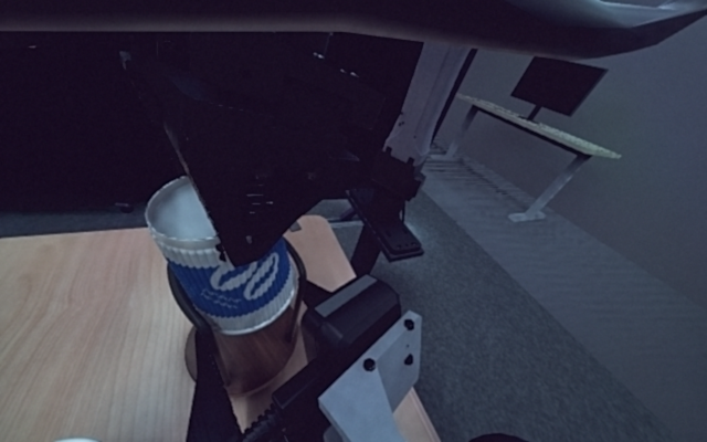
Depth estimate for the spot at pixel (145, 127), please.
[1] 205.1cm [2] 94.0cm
2
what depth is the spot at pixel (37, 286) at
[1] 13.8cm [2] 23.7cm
2
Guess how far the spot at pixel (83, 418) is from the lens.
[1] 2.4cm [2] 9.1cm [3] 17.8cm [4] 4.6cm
3
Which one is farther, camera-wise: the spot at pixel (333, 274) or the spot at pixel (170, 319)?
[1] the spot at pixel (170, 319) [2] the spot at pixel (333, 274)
2
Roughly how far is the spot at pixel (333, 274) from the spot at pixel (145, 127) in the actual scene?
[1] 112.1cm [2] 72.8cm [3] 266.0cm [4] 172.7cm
1
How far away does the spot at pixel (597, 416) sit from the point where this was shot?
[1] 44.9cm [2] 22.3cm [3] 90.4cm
3
